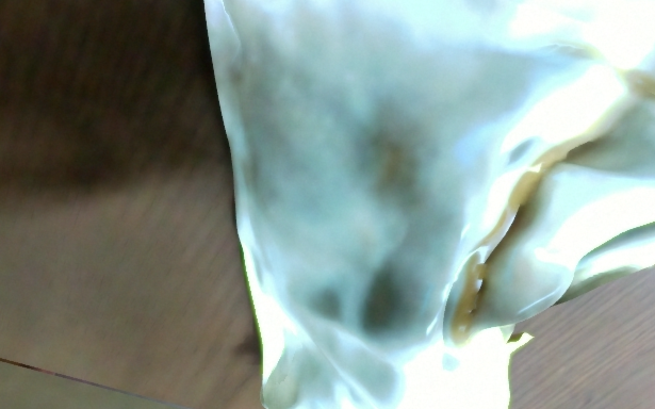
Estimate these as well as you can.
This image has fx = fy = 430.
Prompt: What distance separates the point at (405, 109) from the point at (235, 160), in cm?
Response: 6.3 cm.

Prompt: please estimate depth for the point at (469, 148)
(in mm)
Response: 96 mm.

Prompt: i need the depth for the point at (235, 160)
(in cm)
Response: 14.4 cm.

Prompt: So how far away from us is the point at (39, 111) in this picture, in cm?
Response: 14.6 cm.

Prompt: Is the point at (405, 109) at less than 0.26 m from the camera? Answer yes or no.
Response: Yes.

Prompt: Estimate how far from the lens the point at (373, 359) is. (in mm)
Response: 130 mm.

